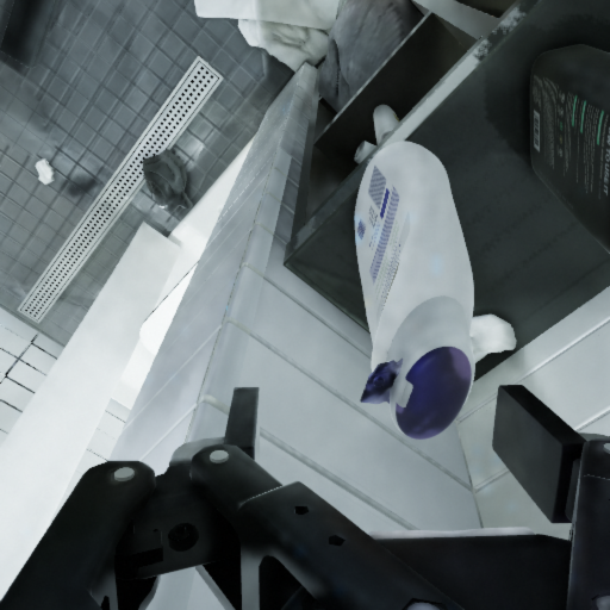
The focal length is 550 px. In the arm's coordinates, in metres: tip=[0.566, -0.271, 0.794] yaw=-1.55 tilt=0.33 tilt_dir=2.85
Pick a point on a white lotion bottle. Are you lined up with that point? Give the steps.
White lotion bottle: pixel (430, 240)
Going straight down, the gripper lands at: (345, 57)
Offset right in the image: about 0.031 m
Offset up in the image: about 0.011 m (measured in the arm's xy plane; from this camera angle, the point appears below the landing spot)
Image right, in the arm's axes = (cos(yaw), sin(yaw)) = (cos(-1.55), sin(-1.55)) = (0.021, -1.000)
Image up, in the arm's axes = (-sin(yaw), cos(yaw)) = (1.000, 0.021)
Move = offset right * image right + offset up * image up = 0.031 * (0.021, -1.000) + 0.011 * (1.000, 0.021) = (0.012, -0.031) m
New position = tip + move = (0.566, -0.271) + (0.012, -0.031) = (0.578, -0.302) m
Distance to move = sqrt(0.012^2 + (-0.031)^2) = 0.033 m
Lined up (within 0.02 m)? 0.033 >= 0.02, so no
